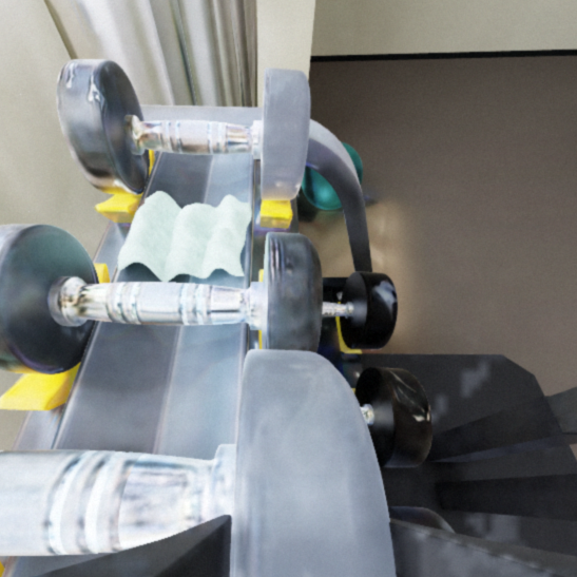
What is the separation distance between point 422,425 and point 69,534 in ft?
1.533

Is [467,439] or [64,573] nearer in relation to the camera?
[64,573]

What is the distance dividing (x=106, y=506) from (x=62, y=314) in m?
0.158

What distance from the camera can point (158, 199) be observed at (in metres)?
0.309

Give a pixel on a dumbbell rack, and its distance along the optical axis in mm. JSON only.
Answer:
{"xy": [352, 203], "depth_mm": 576}

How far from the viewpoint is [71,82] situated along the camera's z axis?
0.275m

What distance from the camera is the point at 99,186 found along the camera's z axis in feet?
1.050

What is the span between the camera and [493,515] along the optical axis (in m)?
0.577

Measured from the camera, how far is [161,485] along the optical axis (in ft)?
0.263

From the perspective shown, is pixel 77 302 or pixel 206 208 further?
pixel 206 208

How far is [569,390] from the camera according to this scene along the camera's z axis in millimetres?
372

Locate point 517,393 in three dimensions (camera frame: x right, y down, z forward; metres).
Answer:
(0.588, 0.298, 0.762)

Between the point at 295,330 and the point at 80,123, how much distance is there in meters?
0.293

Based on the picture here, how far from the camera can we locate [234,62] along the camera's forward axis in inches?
32.86

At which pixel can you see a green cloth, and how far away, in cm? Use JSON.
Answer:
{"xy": [186, 244], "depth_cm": 27.8}

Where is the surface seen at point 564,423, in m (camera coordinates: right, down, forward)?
(0.346, 0.183, 0.370)

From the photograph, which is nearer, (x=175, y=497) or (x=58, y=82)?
(x=175, y=497)

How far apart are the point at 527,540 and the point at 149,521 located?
33.54 inches

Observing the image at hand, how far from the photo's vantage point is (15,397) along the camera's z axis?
18.1cm
